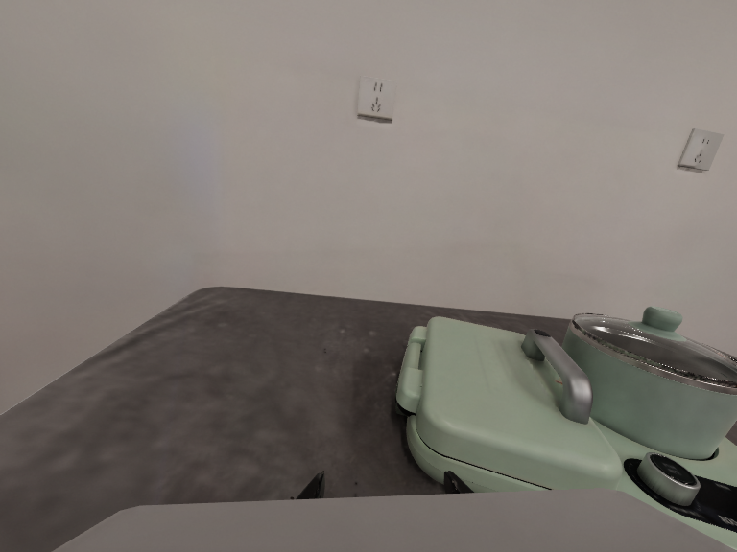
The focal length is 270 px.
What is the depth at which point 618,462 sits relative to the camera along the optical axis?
0.21 meters

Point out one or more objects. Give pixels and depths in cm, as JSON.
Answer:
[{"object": "clear lid", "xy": [662, 346], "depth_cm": 28.2}]

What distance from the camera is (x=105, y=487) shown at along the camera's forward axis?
0.744 ft

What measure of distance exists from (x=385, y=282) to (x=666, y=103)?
0.84 meters

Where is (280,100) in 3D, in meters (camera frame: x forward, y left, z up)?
(0.600, 0.198, 0.397)

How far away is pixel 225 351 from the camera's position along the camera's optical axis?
0.43m

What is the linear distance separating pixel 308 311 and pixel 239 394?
27.9cm

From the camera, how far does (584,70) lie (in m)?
0.63

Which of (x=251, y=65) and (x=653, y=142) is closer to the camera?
(x=251, y=65)

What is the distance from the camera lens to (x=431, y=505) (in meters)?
0.03

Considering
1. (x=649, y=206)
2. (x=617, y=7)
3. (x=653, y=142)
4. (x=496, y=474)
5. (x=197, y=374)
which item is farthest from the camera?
(x=649, y=206)

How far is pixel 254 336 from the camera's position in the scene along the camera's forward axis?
19.03 inches

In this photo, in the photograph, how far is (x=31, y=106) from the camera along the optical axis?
56.8cm

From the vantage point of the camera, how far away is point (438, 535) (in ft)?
0.08

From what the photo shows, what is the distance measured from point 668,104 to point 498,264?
56.1 centimetres

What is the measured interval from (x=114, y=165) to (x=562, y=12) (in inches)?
42.20

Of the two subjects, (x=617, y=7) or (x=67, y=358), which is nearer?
(x=617, y=7)

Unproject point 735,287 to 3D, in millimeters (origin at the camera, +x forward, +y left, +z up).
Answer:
(838, -1156, -35)
